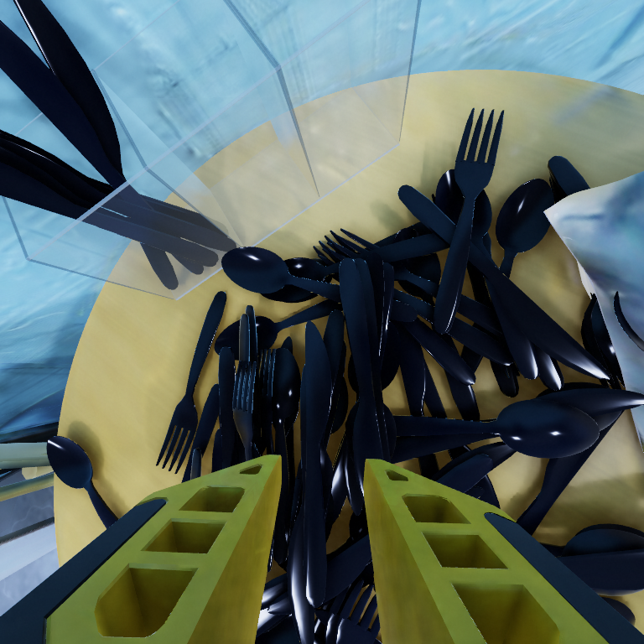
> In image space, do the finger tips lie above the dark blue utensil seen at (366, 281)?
no
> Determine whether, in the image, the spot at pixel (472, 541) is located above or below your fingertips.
below
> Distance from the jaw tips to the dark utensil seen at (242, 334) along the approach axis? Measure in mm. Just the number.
108
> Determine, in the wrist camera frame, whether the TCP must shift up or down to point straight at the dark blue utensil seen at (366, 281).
up
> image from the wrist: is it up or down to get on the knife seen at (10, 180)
up
